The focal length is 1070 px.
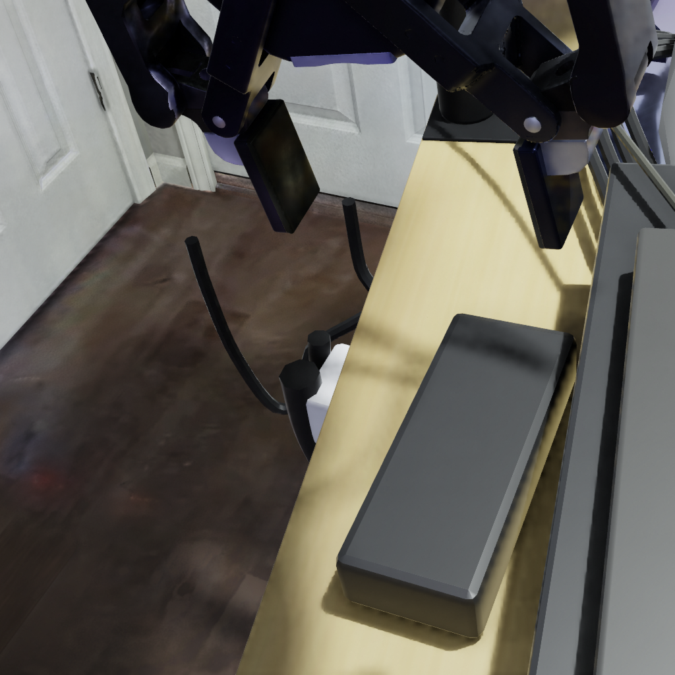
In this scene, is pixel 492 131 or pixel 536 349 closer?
pixel 536 349

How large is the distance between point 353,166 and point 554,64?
203.5 cm

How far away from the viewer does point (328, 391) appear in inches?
24.15

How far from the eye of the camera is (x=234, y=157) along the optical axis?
0.32m

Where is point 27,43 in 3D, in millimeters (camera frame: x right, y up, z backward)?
(-612, 581, -2107)

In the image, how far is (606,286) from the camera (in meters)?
0.47

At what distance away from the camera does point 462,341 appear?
531 mm

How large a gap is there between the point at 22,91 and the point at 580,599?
6.488 feet

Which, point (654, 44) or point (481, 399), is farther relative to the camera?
point (481, 399)

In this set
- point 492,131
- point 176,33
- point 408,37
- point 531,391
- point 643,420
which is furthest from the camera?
point 492,131

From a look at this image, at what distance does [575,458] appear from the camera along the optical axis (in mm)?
407

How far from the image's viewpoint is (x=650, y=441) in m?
0.38

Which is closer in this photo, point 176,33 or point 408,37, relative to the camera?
point 408,37

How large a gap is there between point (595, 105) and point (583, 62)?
0.036 feet

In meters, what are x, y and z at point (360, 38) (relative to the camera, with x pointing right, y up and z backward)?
(0.006, 0.073, -0.260)

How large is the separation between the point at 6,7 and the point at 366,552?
72.84 inches

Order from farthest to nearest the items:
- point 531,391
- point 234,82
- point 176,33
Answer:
point 531,391, point 176,33, point 234,82

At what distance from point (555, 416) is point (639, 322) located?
103 mm

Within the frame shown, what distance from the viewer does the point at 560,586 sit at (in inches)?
14.55

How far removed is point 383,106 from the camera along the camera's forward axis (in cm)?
212.2

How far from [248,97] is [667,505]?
0.629 feet

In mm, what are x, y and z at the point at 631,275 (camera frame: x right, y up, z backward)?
(130, 27, -473)

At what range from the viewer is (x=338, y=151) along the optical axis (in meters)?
2.27
